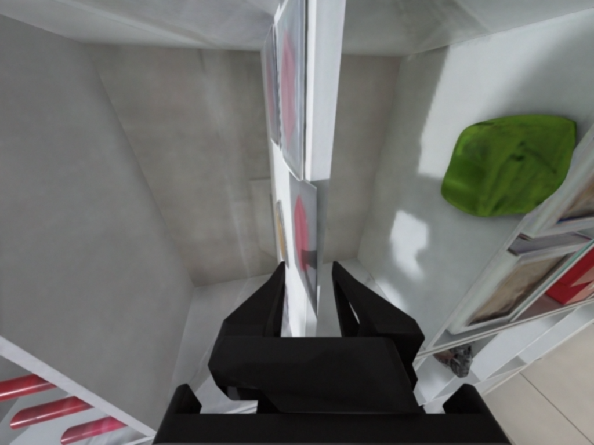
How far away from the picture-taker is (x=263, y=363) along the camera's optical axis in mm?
69

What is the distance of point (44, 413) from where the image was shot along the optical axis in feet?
0.679

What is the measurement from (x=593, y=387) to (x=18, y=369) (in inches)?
65.04

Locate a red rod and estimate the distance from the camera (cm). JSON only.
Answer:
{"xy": [47, 408], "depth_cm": 20.9}

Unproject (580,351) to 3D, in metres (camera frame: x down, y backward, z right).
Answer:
(0.486, -0.721, 1.068)

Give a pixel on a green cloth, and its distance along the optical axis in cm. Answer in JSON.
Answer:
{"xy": [512, 156], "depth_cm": 19.3}

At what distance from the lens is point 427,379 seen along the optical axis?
2.272 ft

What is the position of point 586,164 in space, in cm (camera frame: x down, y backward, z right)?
(-6.5, -21.2, 32.1)

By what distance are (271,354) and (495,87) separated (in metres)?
0.355

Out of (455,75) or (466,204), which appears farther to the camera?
(455,75)

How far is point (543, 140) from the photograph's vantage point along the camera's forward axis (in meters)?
0.175

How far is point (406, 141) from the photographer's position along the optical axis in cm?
36.2

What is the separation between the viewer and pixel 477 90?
24.3 cm

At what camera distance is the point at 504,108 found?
0.721 feet

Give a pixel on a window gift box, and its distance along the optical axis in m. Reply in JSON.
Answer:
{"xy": [575, 216], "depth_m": 0.269}

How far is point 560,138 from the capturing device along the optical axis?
0.170 m

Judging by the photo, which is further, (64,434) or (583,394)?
(583,394)

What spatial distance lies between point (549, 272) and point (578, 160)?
250 millimetres

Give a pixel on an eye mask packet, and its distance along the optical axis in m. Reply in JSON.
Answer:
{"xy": [278, 212], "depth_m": 0.317}

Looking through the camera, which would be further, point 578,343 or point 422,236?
point 578,343

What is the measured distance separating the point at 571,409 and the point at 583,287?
2.697 ft
